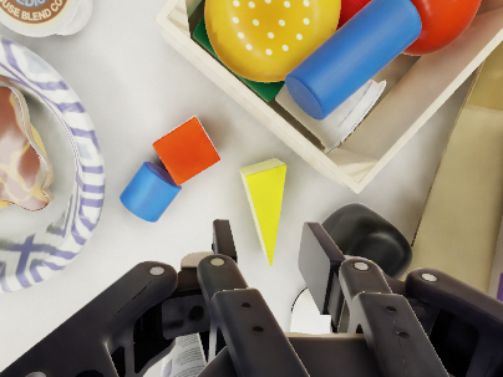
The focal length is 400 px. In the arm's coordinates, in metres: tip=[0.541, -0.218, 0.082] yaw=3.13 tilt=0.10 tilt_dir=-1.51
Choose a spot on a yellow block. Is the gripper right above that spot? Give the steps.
Yellow block: pixel (257, 181)
Going straight down, the gripper lands at: (240, 189)
Offset right in the picture ~ 0.006 m
Offset up in the picture ~ 0.012 m
Picture right, in the arm's axes = (cos(yaw), sin(yaw)) = (cos(3.13), sin(3.13)) = (-1.000, 0.012)
Picture up, in the arm's axes = (-sin(yaw), cos(yaw)) = (-0.012, -1.000)
Move = offset right * picture right + offset up * picture up = 0.006 * (-1.000, 0.012) + 0.012 * (-0.012, -1.000) = (-0.006, -0.012) m
New position = tip + move = (0.541, -0.218) + (-0.006, -0.012) = (0.535, -0.230) m
Length of the move = sqrt((-0.006)**2 + (-0.012)**2) = 0.013 m
Lined up (within 0.02 m)? 0.013 < 0.02, so yes
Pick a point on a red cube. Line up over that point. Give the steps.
Red cube: pixel (197, 148)
Going straight down, the gripper lands at: (240, 189)
Offset right in the picture ~ -0.029 m
Offset up in the picture ~ 0.030 m
Picture right, in the arm's axes = (cos(yaw), sin(yaw)) = (cos(3.13), sin(3.13)) = (-1.000, 0.012)
Picture up, in the arm's axes = (-sin(yaw), cos(yaw)) = (-0.012, -1.000)
Move = offset right * picture right + offset up * picture up = -0.029 * (-1.000, 0.012) + 0.030 * (-0.012, -1.000) = (0.029, -0.030) m
New position = tip + move = (0.541, -0.218) + (0.029, -0.030) = (0.570, -0.248) m
Length of the move = sqrt(0.029**2 + (-0.030)**2) = 0.042 m
Lined up before the move (within 0.02 m)? 0.042 >= 0.02, so no
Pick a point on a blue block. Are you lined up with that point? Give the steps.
Blue block: pixel (389, 29)
Going straight down, the gripper lands at: (240, 189)
Offset right in the picture ~ 0.055 m
Offset up in the picture ~ 0.091 m
Picture right, in the arm's axes = (cos(yaw), sin(yaw)) = (cos(3.13), sin(3.13)) = (-1.000, 0.012)
Picture up, in the arm's axes = (-sin(yaw), cos(yaw)) = (-0.012, -1.000)
Move = offset right * picture right + offset up * picture up = 0.055 * (-1.000, 0.012) + 0.091 * (-0.012, -1.000) = (-0.056, -0.090) m
New position = tip + move = (0.541, -0.218) + (-0.056, -0.090) = (0.485, -0.308) m
Length of the move = sqrt((-0.056)**2 + (-0.090)**2) = 0.106 m
Lined up (within 0.02 m)? 0.106 >= 0.02, so no
